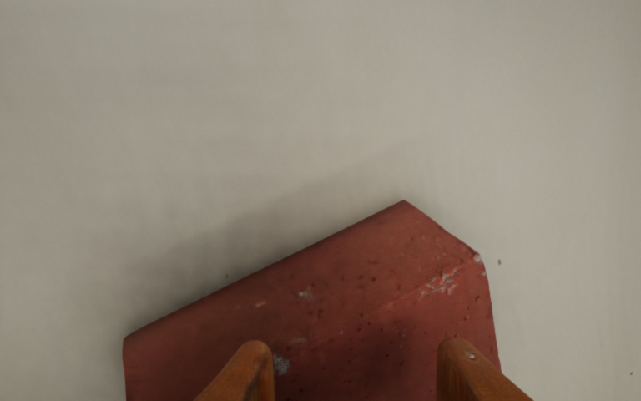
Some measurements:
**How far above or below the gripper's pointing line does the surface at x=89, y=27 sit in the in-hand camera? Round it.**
up: 3 in

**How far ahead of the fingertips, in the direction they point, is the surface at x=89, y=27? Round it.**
2 in

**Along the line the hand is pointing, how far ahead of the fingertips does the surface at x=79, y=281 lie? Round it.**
2 in

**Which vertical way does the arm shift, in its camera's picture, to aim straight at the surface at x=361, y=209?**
up

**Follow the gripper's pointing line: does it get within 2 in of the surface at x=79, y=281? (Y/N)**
N

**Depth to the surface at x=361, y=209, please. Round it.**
8 in

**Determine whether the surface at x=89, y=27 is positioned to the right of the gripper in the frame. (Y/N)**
N

